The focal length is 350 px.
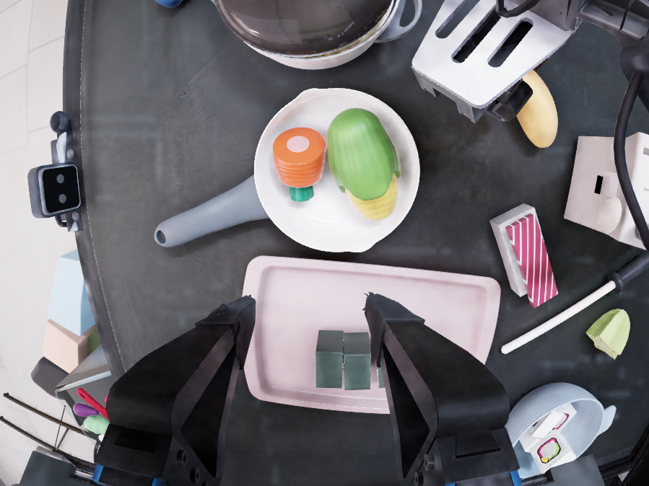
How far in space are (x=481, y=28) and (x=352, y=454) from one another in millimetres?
402

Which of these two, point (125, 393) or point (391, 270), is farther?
point (391, 270)

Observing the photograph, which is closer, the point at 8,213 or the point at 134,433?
the point at 134,433

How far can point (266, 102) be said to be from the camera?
0.256 m

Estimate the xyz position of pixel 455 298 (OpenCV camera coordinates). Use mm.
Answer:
(112, 47, 286)

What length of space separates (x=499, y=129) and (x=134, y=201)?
1.034 feet

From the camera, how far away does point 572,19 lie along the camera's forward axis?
10.1cm

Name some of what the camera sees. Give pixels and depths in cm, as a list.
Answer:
- pink striped block (531, 275): 25.0 cm
- dark handled utensil (617, 285): 25.7 cm

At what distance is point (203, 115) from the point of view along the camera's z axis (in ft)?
0.853

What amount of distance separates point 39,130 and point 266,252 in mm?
1360

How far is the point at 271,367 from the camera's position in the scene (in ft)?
1.030

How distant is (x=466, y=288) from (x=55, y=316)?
118.0 centimetres

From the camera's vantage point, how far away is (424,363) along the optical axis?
90mm

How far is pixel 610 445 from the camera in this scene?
0.338m

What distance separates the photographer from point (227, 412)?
0.371 feet

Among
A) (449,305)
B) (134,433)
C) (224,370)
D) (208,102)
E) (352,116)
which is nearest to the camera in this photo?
(134,433)

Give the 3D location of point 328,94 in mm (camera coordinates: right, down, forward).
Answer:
(3, -104, 233)

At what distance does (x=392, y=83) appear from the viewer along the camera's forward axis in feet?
0.809
